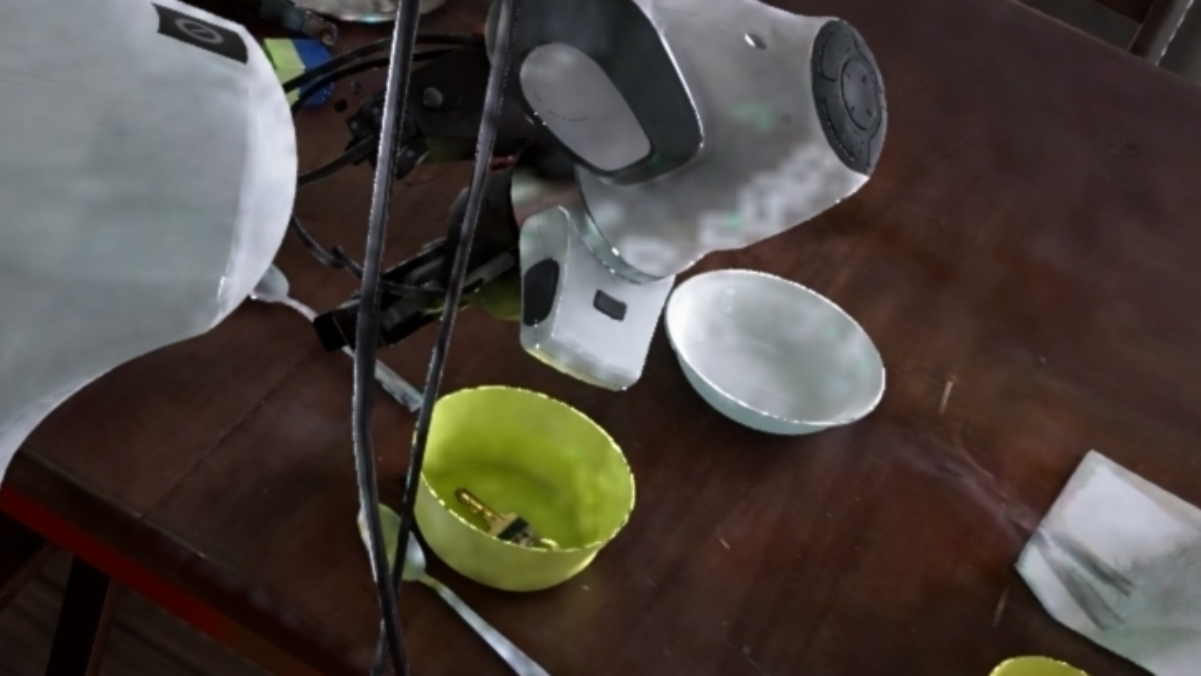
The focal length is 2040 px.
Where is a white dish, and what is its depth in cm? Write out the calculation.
Location: (771, 350)
Edges: (667, 302), (874, 406)
Apparent span = √((874 − 667)² + (406 − 302)²) = 232 px
Physical span ≈ 13.5 cm
Depth = focal length × physical span ÷ apparent span = 2040 × 13.5 ÷ 232 = 118.7 cm
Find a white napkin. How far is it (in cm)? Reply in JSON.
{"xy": [1112, 584], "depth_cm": 117.4}
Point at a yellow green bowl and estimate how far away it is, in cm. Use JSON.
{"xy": [477, 444], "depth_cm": 111.7}
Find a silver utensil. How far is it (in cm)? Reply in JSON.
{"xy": [506, 648], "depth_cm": 102.2}
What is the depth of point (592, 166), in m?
0.91
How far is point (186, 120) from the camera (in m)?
0.55
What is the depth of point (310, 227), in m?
1.25
